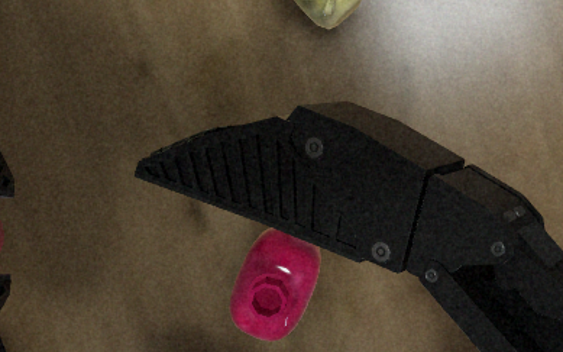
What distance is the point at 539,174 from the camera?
0.354m

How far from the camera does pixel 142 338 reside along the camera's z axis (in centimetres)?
38.0

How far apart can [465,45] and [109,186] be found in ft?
0.486

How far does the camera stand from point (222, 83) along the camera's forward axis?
36.2 cm

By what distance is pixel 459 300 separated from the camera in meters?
0.196

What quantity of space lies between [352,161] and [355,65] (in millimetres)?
154

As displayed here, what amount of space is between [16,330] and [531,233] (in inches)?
9.85

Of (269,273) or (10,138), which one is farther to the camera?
(10,138)

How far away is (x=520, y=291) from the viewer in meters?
0.193

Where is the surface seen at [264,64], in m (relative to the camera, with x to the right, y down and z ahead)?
(-0.007, -0.042, 0.359)

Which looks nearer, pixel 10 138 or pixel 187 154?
pixel 187 154

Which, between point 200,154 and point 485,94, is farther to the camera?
point 485,94

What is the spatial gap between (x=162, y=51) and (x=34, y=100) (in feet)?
0.179

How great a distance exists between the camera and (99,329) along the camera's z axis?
0.381m

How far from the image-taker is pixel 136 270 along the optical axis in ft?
1.234

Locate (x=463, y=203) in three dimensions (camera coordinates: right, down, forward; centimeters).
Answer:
(3.8, 0.6, 19.4)

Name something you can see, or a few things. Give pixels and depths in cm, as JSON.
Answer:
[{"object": "hot pink polish bottle", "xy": [285, 277], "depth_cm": 33.1}]

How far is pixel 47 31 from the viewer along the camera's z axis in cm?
36.6
